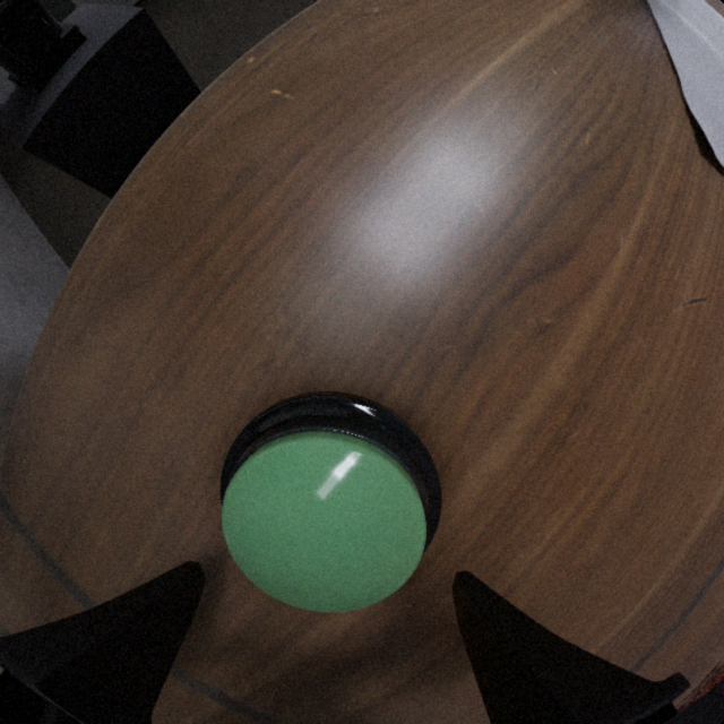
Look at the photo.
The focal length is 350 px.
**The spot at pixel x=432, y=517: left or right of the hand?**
It's right for the spot at pixel x=432, y=517.

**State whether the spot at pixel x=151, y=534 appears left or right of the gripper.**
Pretty sure it's left.

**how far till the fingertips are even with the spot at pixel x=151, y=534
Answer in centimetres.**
About 3.6 cm, forward only.

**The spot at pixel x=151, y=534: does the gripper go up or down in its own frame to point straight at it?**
It's down.

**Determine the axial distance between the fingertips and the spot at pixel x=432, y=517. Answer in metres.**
That'd be 0.028 m.

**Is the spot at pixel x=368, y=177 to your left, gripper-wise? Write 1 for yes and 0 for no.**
0

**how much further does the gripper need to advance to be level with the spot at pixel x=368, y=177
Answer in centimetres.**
Something like 7.2 cm.

